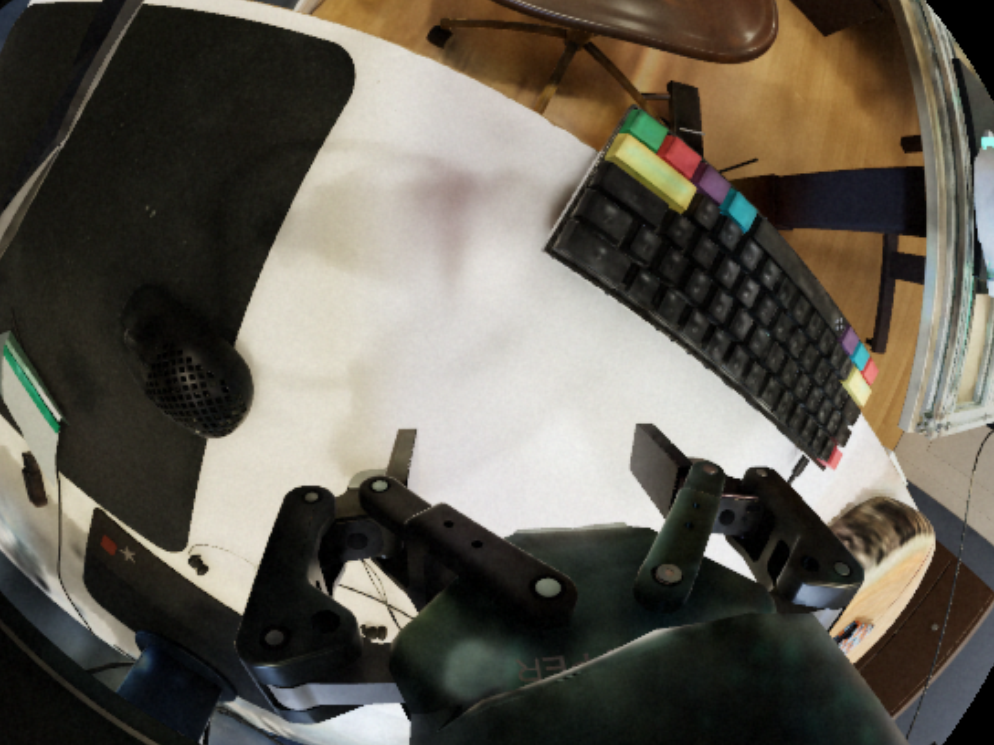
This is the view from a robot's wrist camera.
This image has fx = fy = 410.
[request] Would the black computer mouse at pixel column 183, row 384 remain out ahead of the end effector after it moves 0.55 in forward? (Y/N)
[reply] Y
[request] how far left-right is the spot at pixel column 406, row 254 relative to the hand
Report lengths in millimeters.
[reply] Probably 54 mm left.
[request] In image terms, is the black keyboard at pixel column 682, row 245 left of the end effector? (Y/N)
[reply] N
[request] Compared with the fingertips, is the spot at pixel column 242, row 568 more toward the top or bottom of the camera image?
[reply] The spot at pixel column 242, row 568 is closer to the bottom edge than the fingertips.
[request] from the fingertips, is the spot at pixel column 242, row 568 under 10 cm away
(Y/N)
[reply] N
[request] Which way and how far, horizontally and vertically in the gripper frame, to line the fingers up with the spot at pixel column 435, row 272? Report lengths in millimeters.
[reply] Aligning the claw with the spot at pixel column 435, row 272 in the tool frame takes 39 mm left and 61 mm up.
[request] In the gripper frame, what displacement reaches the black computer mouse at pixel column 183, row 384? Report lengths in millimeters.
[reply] Shift 181 mm left, 12 mm up and 34 mm forward.
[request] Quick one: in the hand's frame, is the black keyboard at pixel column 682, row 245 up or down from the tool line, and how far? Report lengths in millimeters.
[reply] The gripper's vertical error to the black keyboard at pixel column 682, row 245, expressed in its own frame, is 83 mm up.
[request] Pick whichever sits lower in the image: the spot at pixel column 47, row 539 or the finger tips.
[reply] The spot at pixel column 47, row 539 is lower in the image.
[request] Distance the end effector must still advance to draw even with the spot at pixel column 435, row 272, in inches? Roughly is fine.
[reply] I'd say 3 in.
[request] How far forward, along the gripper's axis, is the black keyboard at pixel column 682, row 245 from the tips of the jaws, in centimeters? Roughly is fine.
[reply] Approximately 4 cm.
